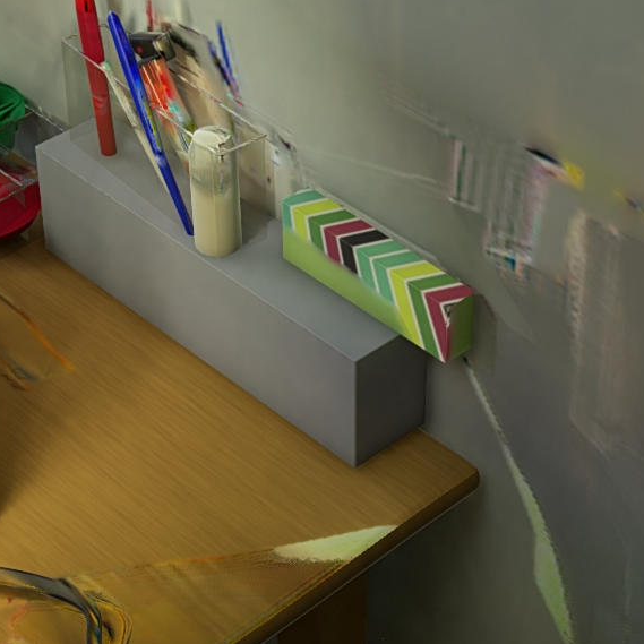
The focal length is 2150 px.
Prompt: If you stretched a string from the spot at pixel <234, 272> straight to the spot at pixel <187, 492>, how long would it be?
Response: About 0.16 m.

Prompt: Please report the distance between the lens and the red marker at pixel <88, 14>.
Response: 1.54 m or so.

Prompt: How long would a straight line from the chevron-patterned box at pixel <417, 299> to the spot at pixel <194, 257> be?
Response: Somewhere around 0.19 m.

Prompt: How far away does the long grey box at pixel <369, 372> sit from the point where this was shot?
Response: Its depth is about 1.45 m.

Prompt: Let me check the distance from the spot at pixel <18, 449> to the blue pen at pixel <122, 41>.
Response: That's roughly 0.30 m.

